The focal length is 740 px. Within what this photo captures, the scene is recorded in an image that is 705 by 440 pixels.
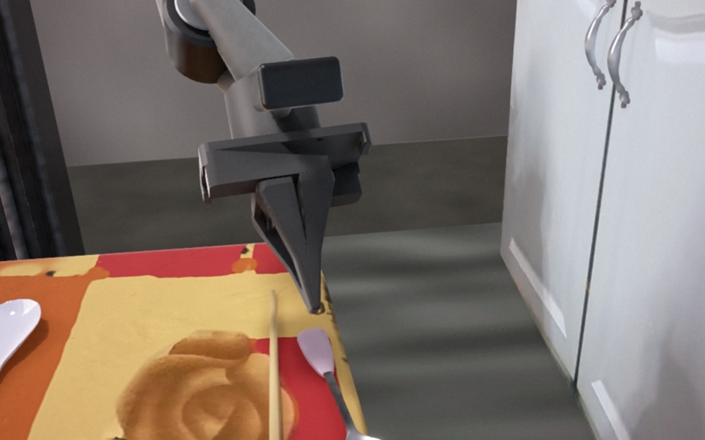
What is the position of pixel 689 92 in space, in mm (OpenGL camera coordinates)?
(328, 125, -723)

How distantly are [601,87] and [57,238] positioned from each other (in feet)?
2.46

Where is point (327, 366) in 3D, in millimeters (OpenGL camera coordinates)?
(-16, -92, -470)

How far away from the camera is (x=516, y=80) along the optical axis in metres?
1.32

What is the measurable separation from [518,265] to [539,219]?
0.17m

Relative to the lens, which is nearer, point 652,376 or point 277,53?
point 277,53

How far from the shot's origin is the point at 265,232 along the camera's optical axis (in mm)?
464

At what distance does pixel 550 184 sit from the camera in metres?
1.17

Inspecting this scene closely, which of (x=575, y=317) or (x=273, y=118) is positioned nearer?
(x=273, y=118)

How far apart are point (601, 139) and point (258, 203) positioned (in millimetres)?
641

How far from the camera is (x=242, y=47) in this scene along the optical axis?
0.45 m

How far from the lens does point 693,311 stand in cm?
73.9

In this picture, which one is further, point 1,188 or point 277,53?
point 1,188

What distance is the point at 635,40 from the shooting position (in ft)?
2.73

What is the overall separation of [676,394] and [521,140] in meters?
0.62

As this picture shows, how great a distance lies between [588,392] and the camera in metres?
1.05

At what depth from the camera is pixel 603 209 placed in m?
0.95
